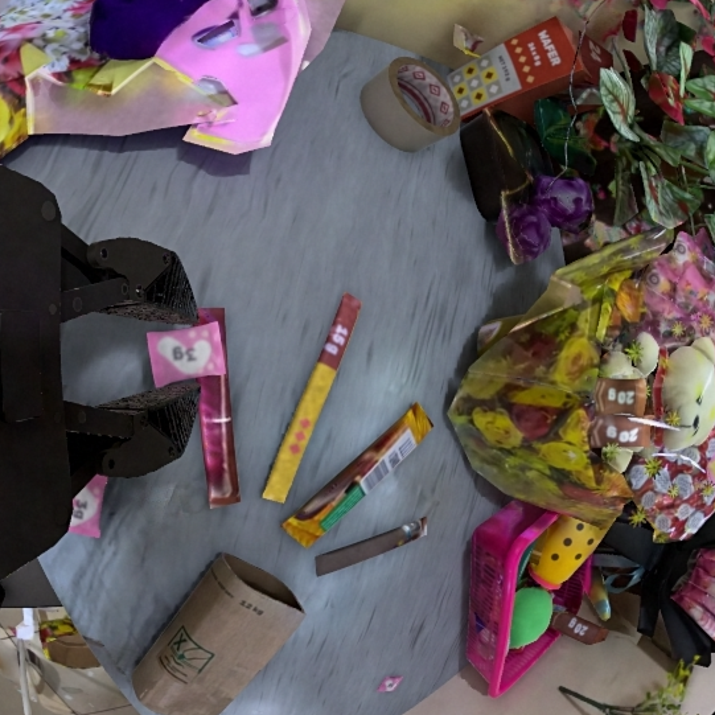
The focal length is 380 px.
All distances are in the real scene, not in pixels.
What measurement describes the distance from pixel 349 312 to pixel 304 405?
8.0cm

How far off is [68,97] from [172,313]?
0.194 m

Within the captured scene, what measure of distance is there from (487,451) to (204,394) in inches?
10.27

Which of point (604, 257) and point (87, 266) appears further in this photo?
point (604, 257)

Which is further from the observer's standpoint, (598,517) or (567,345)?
(598,517)

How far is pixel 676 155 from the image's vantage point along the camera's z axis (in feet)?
0.636

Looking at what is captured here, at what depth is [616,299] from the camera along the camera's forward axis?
0.283 meters

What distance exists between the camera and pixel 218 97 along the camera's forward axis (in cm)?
20.2

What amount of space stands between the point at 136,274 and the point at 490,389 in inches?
11.50

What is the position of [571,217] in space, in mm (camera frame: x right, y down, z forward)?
(232, -152, 347)

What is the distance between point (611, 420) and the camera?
249mm

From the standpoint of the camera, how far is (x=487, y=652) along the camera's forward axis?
0.378 metres

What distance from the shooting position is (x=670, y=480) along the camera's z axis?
279 millimetres

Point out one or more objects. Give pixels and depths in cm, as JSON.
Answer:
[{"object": "pink candy", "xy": [196, 346], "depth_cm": 18.4}, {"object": "pink paper", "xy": [270, 61], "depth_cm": 20.6}, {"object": "wrapped teddy bear bouquet", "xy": [657, 438], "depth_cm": 24.1}, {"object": "floral packaging", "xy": [32, 87], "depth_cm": 13.6}, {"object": "brown cardboard tube", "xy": [264, 615], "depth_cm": 20.4}]

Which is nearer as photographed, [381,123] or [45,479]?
[45,479]

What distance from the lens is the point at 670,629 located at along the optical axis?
0.316 metres

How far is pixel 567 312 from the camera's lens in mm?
303

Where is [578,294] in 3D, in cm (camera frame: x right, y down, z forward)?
(20.5, -6.0, 31.0)
